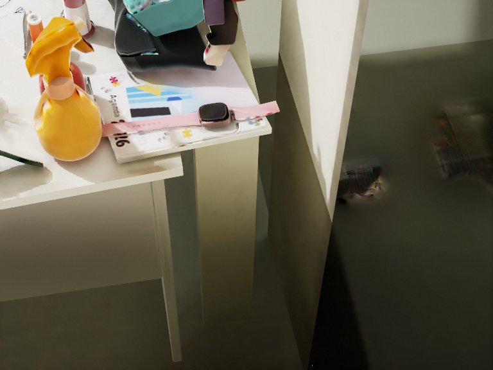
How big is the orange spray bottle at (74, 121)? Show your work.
Real size ≈ 8.4 cm
Endpoints: (35, 130), (100, 116)
Size in the image = sqrt((100 - 35)^2 + (130 - 116)^2) = 66 px
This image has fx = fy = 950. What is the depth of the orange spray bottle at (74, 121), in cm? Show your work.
Distance from the camera = focal length * real size / size in the image = 950 * 8.4 / 66 = 120.9 cm
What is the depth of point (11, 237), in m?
1.341
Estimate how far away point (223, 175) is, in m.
1.414
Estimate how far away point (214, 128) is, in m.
1.256
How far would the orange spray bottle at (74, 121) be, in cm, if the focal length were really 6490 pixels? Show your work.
Distance from the camera = focal length * real size / size in the image = 6490 * 8.4 / 66 = 826.0 cm
